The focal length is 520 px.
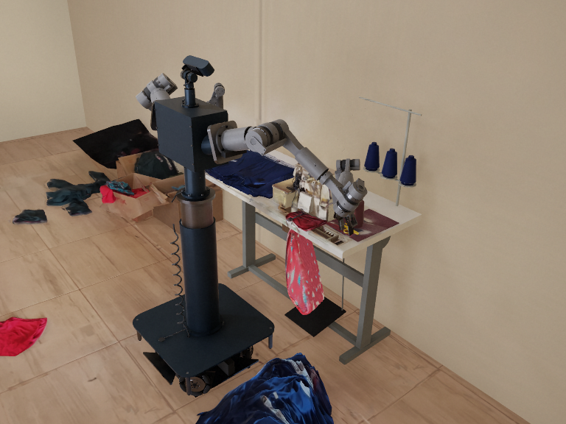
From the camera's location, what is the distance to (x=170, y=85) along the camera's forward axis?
2.292 meters

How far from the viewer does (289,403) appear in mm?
2187

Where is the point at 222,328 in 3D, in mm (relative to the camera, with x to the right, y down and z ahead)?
(-290, 557, 2470)

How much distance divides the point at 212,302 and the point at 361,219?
2.550 feet

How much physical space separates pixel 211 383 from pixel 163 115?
1.226 metres

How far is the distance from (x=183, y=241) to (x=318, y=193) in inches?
24.65

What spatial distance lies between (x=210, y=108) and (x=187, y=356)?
109.5 centimetres

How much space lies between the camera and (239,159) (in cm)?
285.7

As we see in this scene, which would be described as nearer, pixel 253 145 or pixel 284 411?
pixel 253 145

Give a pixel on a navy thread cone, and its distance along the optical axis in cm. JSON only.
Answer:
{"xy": [410, 171], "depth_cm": 232.3}

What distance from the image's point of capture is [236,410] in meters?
2.223

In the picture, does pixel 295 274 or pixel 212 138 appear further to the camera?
pixel 295 274

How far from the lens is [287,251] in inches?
92.51

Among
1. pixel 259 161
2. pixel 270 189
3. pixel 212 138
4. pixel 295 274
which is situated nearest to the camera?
pixel 212 138

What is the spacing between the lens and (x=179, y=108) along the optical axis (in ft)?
6.473

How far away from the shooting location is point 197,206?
213.7 centimetres

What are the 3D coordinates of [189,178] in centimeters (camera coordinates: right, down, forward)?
(-37.8, -13.6, 210.7)

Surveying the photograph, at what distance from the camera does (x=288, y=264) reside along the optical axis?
92.23 inches

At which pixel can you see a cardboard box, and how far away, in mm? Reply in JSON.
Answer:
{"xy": [148, 200], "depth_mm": 3769}
